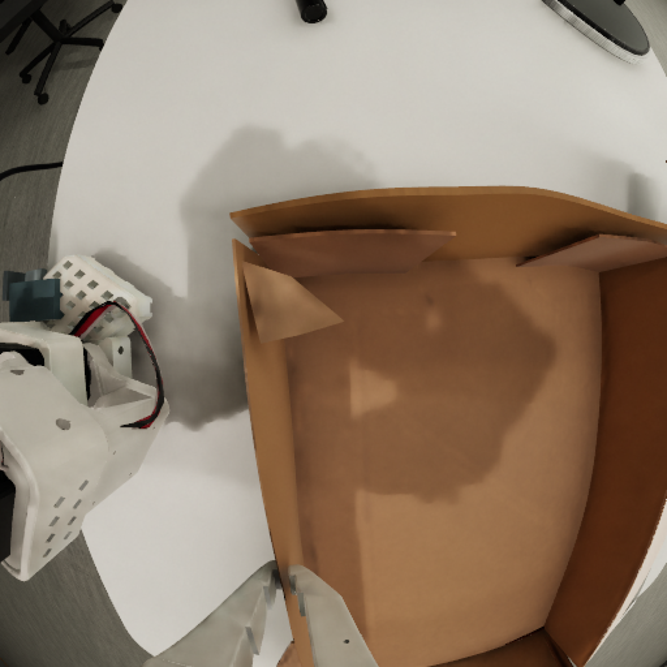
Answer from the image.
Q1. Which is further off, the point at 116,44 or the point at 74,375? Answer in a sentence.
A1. Of the point at 116,44 and the point at 74,375, the one sitting further away is the point at 116,44.

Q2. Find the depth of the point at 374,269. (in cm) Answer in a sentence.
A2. In this image, the depth of the point at 374,269 is roughly 13.4 centimetres.

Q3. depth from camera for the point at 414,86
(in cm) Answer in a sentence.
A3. The estimated depth of the point at 414,86 from the camera is 14.4 centimetres.

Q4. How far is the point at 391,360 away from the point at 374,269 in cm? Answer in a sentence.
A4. The point at 391,360 and the point at 374,269 are 4.2 centimetres apart.

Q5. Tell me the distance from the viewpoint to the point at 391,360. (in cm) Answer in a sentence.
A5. The z-distance from the camera to the point at 391,360 is 14.6 centimetres.

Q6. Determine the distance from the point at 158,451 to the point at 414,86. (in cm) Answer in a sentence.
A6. The distance of the point at 158,451 from the point at 414,86 is about 24.3 centimetres.

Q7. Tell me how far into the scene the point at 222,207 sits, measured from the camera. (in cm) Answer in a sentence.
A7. Looking through the camera, the point at 222,207 is about 14.5 centimetres away.

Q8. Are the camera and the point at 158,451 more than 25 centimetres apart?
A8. No

